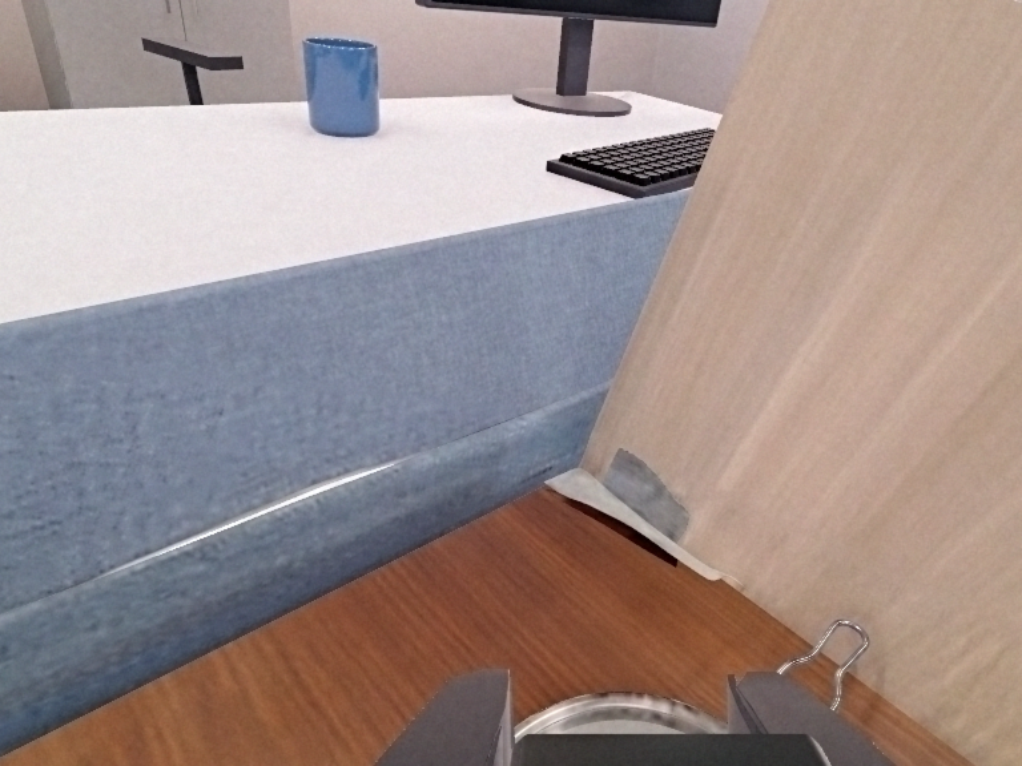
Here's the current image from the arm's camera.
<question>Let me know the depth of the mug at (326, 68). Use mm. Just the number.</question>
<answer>748</answer>
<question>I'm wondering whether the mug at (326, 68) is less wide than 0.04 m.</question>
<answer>no</answer>
